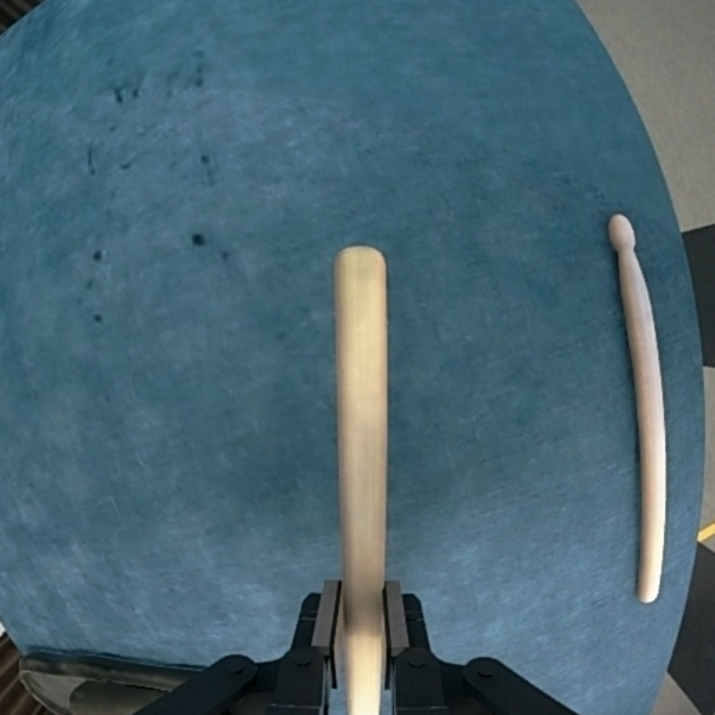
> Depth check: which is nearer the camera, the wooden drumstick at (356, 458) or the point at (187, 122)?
wooden drumstick at (356, 458)
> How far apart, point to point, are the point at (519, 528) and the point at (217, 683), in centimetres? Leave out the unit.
15.9
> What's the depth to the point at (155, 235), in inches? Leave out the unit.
6.7
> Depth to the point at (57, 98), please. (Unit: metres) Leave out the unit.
0.164
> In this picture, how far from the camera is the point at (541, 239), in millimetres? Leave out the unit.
164
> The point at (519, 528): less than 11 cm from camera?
nope
